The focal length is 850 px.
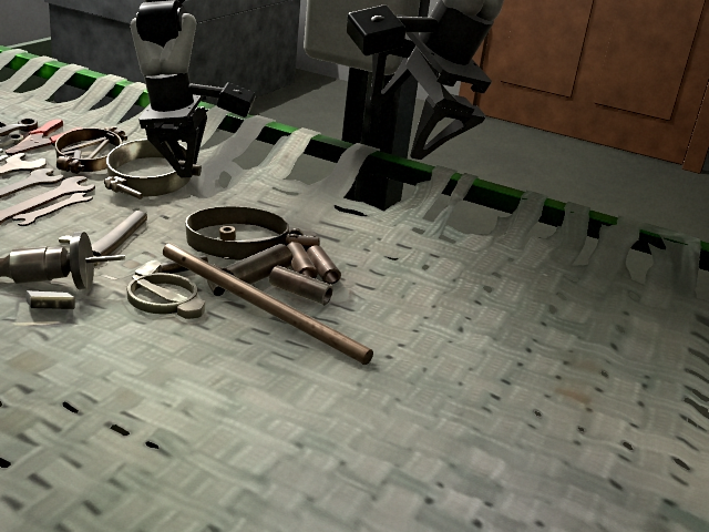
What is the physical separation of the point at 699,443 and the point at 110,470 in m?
0.600

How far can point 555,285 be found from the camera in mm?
1160

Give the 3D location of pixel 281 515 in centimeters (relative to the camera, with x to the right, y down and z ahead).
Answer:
(-6.3, 21.8, 74.1)

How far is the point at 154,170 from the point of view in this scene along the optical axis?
1385 mm

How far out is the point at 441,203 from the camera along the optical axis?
2682mm

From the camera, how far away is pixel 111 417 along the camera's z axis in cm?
83.3

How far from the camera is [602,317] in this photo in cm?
110.6

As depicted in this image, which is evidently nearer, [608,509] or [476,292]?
[608,509]

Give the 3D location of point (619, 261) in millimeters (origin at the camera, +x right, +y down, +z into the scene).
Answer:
(376, -7, 1205)

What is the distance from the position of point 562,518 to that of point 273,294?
1.584ft

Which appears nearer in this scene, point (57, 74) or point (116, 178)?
point (116, 178)

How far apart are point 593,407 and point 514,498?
0.627 ft

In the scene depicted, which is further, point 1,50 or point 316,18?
point 1,50

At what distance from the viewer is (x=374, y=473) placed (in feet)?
2.642

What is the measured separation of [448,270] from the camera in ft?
3.865

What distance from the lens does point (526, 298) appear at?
1133 millimetres

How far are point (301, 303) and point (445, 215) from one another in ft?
1.021

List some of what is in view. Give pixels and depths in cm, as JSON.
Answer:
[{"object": "grey metal chuck", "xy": [47, 258], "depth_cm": 103.5}, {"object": "open end wrench", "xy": [70, 185], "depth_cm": 131.4}, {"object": "large metal ring", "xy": [137, 186], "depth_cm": 130.7}, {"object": "long brown metal rod", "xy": [329, 337], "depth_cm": 98.6}]
